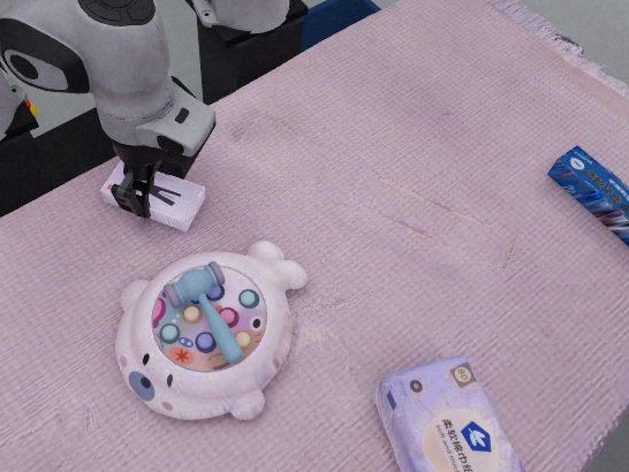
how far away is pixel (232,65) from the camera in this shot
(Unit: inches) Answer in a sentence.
From where the picture was taken, pixel (232,65) is about 44.6 inches away.
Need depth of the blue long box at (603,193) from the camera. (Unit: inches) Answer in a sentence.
Seen from the camera, the blue long box at (603,193) lies at a depth of 37.2 inches.
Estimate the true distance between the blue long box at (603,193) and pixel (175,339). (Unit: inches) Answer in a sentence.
As the crow flies, the blue long box at (603,193) to pixel (175,339) is 25.1 inches.
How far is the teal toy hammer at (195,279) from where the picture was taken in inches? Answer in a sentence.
In camera coordinates, the teal toy hammer at (195,279) has a depth of 30.0 inches.
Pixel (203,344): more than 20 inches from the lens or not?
Yep.
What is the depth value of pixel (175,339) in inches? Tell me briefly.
The distance from the camera to pixel (175,339) is 30.0 inches.
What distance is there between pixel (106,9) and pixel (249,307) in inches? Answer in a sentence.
Pixel (249,307) lies at a distance from pixel (106,9) of about 14.9 inches.
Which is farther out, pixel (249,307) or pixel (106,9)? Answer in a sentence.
Comparing how far pixel (249,307) and pixel (106,9) are from the camera, the farther is pixel (249,307).
